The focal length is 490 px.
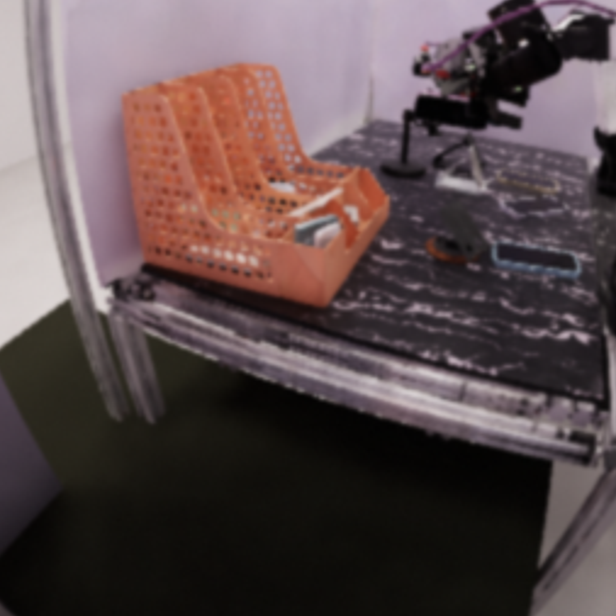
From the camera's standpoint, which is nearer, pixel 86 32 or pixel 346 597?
pixel 86 32

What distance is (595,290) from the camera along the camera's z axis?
0.687m

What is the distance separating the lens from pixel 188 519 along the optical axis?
2.380ft

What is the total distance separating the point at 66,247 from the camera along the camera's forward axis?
0.680m

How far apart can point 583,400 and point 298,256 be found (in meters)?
0.405

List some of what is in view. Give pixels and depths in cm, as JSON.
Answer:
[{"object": "phone", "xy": [519, 254], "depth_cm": 76.6}, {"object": "orange organizer tray", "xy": [176, 135], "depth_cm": 62.2}]

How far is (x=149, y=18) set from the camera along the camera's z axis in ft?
2.081

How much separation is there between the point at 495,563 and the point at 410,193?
74.4cm

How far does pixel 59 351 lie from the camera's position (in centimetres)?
104.9

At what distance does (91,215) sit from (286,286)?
314 mm

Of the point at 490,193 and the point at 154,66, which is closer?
the point at 154,66

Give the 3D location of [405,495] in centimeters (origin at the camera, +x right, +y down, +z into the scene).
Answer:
(14.9, 31.0, 75.5)

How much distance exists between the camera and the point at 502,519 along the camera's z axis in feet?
2.280

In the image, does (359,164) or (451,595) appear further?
(359,164)

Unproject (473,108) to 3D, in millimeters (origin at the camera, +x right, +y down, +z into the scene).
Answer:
(239, -291, 645)

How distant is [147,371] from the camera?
83.8 cm

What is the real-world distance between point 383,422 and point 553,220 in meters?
0.534

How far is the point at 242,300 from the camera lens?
0.692m
